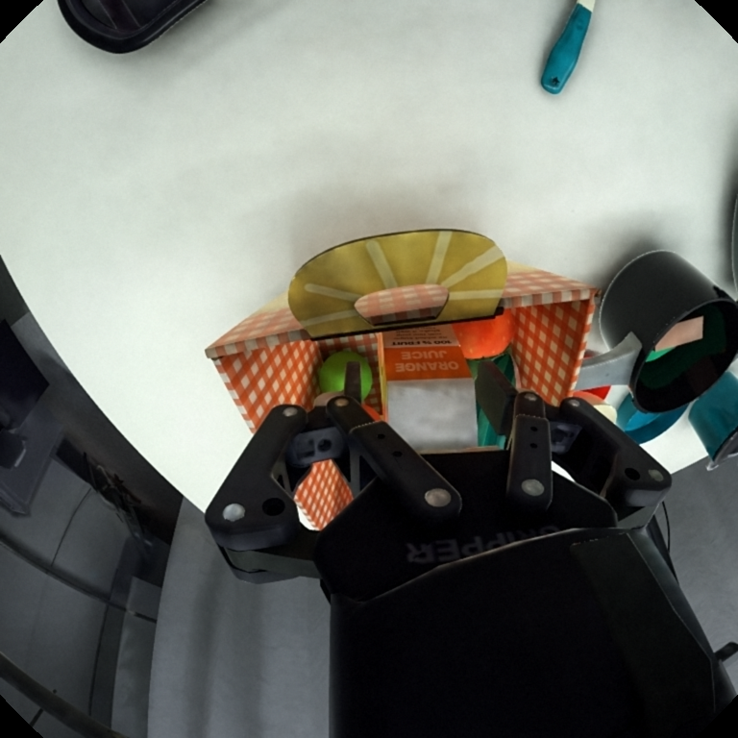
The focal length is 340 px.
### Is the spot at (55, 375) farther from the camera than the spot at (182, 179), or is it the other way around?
The spot at (55, 375), I'd say.

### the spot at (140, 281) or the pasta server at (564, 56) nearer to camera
Should be the pasta server at (564, 56).

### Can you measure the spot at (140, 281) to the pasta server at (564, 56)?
Looks like 326 mm.

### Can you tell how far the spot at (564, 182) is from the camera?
The depth is 175 mm.

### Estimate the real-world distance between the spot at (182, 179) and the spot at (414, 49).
Estimated: 160 mm.

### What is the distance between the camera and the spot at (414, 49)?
Its depth is about 128 mm.

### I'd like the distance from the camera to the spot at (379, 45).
About 126 mm from the camera.

